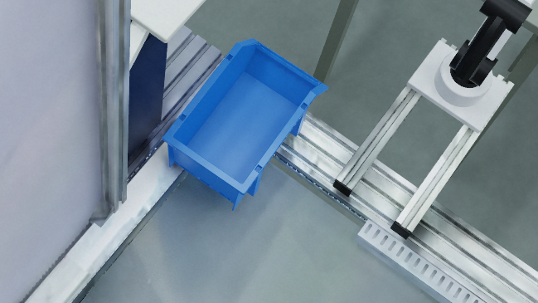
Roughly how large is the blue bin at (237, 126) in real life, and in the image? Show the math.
Physical size: about 23.3 cm
Edges: (198, 179), (285, 58)
Size in the image = sqrt((285 - 198)^2 + (179 - 58)^2) = 149 px
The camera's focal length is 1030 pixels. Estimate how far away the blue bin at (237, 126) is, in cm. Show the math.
Distance = focal length * physical size / size in the image = 1030 * 23.3 / 149 = 161.1 cm
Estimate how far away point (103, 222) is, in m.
1.528
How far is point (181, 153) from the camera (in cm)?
152.7
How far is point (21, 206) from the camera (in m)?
1.229
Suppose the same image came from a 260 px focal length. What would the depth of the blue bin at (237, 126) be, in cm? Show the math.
Distance = focal length * physical size / size in the image = 260 * 23.3 / 149 = 40.7 cm
